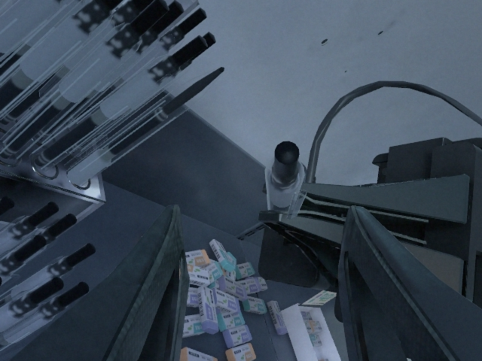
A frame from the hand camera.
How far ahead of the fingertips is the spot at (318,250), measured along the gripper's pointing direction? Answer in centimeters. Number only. 3.6
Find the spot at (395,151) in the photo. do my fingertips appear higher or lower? lower
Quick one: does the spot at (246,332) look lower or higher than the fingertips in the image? lower
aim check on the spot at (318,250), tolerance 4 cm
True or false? false
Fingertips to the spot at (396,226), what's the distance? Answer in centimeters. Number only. 11.2
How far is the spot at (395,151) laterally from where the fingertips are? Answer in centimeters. 7.6 right
